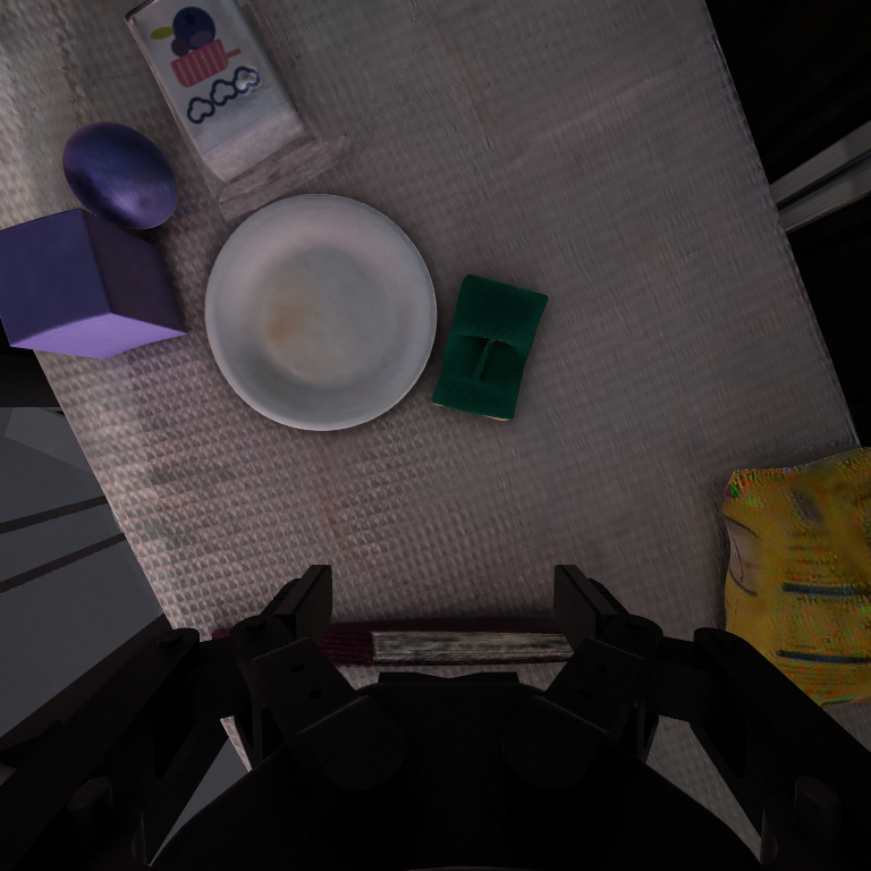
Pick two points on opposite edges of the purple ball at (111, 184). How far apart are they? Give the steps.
Physical span ≈ 6.2 cm
Opposite edges: (88, 208), (153, 143)
Apparent span = sqrt((153 - 88)^2 + (208 - 143)^2) = 92 px
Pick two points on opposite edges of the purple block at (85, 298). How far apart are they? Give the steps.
Physical span ≈ 10.3 cm
Opposite edges: (60, 212), (104, 359)
Apparent span = sqrt((104 - 60)^2 + (359 - 212)^2) = 153 px
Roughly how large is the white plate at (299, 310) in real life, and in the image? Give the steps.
Physical span ≈ 17.6 cm
Opposite edges: (320, 194), (320, 430)
Apparent span = 430 - 194 = 236 px
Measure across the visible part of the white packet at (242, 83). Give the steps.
Physical span ≈ 8.7 cm
Opposite edges: (174, 118), (287, 61)
Apparent span = sqrt((287 - 174)^2 + (118 - 61)^2) = 127 px
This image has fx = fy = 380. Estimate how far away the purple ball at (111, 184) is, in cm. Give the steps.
Distance from the camera = focal length * physical span / apparent span = 380 * 6.2 / 92 = 25.6 cm
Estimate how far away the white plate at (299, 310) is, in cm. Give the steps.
Distance from the camera = focal length * physical span / apparent span = 380 * 17.6 / 236 = 28.3 cm
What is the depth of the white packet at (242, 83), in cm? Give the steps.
Distance from the camera = focal length * physical span / apparent span = 380 * 8.7 / 127 = 26.0 cm
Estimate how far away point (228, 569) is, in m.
0.32
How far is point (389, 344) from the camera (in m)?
0.30
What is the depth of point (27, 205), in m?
0.29
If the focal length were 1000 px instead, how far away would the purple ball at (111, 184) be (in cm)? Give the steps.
Distance from the camera = focal length * physical span / apparent span = 1000 * 6.2 / 92 = 67.4 cm
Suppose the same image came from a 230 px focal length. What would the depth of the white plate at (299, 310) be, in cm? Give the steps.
Distance from the camera = focal length * physical span / apparent span = 230 * 17.6 / 236 = 17.2 cm
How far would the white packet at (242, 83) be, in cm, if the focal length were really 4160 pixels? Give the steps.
Distance from the camera = focal length * physical span / apparent span = 4160 * 8.7 / 127 = 285.0 cm
